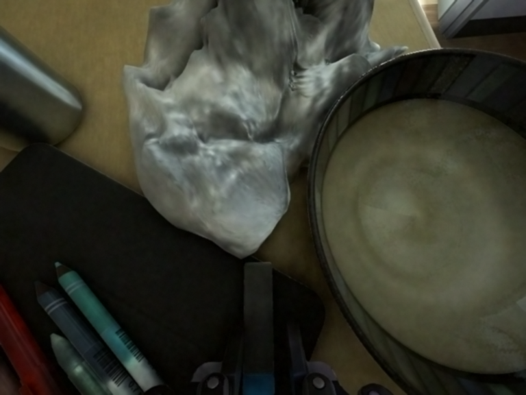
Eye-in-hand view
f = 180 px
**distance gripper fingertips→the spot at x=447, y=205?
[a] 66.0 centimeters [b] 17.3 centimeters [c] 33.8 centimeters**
[b] 17.3 centimeters

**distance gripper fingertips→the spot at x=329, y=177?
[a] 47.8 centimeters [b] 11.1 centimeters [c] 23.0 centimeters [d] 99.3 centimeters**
[b] 11.1 centimeters

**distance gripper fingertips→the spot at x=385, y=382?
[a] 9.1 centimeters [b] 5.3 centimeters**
[a] 9.1 centimeters

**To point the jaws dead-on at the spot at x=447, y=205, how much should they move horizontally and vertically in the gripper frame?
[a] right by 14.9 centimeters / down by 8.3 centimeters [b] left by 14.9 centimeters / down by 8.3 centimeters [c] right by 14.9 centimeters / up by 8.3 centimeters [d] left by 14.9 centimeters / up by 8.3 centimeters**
[c] right by 14.9 centimeters / up by 8.3 centimeters

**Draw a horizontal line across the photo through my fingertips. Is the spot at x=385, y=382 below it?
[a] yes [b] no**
[a] yes

